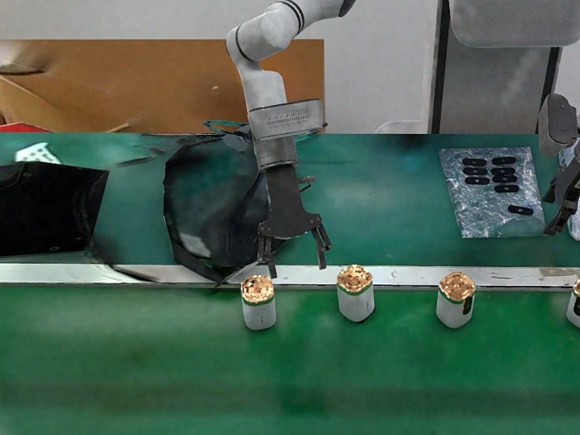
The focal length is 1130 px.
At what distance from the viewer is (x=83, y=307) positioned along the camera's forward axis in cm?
179.5

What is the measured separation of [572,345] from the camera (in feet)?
5.633

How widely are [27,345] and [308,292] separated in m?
0.446

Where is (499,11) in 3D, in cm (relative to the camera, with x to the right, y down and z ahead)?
(31.0, -30.4, 166.4)

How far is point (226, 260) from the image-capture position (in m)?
1.794

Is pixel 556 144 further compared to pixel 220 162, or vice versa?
pixel 220 162

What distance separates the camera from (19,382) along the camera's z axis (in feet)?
5.604

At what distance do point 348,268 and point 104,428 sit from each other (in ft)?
1.435

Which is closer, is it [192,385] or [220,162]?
[192,385]

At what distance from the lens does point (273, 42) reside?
154.9cm

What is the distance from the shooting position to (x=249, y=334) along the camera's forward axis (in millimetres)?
1751

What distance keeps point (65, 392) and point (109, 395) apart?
6.6 cm

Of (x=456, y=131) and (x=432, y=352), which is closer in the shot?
(x=432, y=352)

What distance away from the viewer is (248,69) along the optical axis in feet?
5.197

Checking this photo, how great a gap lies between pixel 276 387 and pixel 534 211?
1.761 feet

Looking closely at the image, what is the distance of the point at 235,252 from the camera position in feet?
5.917

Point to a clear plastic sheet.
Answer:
[480, 219]

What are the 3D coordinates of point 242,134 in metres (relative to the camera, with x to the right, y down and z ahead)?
(-0.081, -0.140, 1.909)

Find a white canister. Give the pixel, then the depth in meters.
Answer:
(356,285), 1.712 meters
